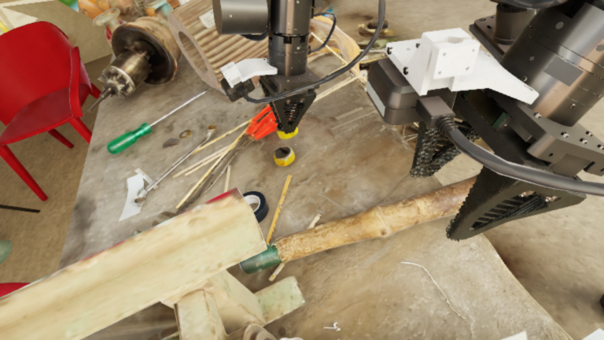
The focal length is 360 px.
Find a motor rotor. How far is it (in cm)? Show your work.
Pixel: (147, 55)
Endpoints: (113, 51), (175, 72)
Apparent span = sqrt((175 - 113)^2 + (72 - 51)^2) = 65 px
Real span ≈ 17.0 cm
Distance from the camera = focal length * real span / apparent span = 360 * 17.0 / 65 = 94.2 cm
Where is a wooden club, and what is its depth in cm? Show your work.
Pixel: (314, 239)
Endpoints: (356, 213), (364, 239)
Apparent span = sqrt((364 - 356)^2 + (239 - 213)^2) = 27 px
Real span ≈ 3.4 cm
Distance from the camera = focal length * real span / apparent span = 360 * 3.4 / 27 = 45.3 cm
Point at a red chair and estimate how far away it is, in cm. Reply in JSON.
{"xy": [75, 86], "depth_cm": 179.0}
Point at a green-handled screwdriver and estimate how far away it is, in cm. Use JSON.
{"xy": [134, 134], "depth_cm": 80.9}
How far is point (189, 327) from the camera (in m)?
0.23
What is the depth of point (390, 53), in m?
0.21
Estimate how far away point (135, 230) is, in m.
0.59
